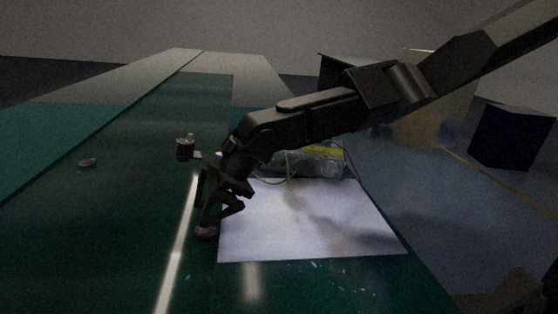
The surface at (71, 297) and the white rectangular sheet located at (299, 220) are 36.9 centimetres apart.
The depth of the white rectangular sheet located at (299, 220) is 54.1 centimetres.
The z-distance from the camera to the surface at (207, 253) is 45.1 centimetres.
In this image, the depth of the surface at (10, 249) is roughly 42.4 centimetres.
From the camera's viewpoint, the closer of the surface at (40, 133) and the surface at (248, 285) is the surface at (248, 285).
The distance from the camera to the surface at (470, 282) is 137.1 centimetres.
